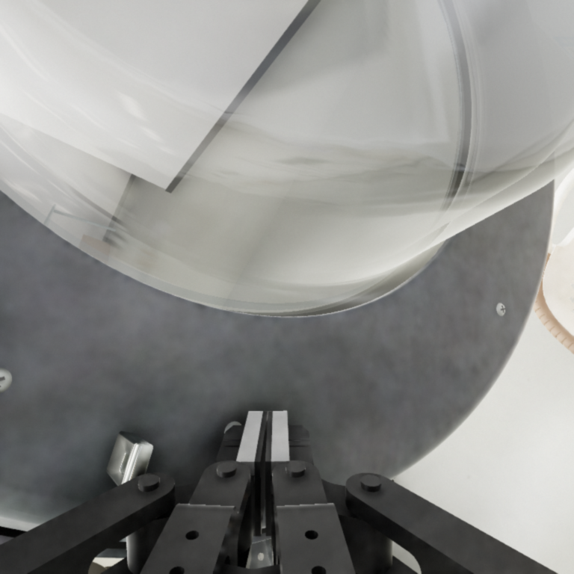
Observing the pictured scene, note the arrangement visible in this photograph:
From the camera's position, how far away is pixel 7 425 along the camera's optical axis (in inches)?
4.93

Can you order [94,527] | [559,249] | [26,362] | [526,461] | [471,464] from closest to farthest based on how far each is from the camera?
[94,527]
[26,362]
[559,249]
[526,461]
[471,464]

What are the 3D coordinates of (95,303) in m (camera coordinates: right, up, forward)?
(-0.061, -0.005, 0.142)

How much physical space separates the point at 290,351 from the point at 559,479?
0.443 m

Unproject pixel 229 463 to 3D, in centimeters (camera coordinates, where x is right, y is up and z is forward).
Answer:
(-1.5, -4.6, 11.4)

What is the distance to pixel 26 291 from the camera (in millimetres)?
132

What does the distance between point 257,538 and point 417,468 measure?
495 mm

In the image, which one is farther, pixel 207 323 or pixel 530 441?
pixel 530 441

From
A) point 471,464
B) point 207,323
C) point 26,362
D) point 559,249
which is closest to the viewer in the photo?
point 26,362

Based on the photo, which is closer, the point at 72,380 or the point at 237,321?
the point at 72,380

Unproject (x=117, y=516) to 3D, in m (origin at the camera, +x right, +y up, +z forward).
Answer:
(-0.037, -0.049, 0.096)

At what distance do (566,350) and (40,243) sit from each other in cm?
54.6

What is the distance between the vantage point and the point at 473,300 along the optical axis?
240 millimetres

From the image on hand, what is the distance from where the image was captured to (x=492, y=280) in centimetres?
25.1

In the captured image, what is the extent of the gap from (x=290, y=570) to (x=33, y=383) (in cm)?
9.5

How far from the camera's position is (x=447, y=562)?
0.276 feet

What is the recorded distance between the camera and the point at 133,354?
0.477 ft

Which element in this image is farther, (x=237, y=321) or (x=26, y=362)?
(x=237, y=321)

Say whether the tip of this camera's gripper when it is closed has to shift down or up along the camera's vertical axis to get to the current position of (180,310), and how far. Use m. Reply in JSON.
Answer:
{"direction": "up", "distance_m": 0.046}

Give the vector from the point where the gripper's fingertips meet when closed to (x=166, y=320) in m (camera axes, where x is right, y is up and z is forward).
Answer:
(-0.035, 0.043, 0.001)

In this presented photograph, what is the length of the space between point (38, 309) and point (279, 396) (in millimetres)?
88

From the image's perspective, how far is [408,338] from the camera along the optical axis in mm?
211

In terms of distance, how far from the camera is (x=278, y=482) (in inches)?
4.27

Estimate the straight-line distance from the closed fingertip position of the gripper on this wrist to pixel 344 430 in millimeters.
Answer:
45

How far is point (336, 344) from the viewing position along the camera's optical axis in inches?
7.42

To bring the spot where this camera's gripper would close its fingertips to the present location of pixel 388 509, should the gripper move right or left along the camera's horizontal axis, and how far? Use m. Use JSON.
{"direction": "right", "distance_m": 0.029}

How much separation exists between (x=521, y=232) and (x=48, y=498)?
0.898 feet
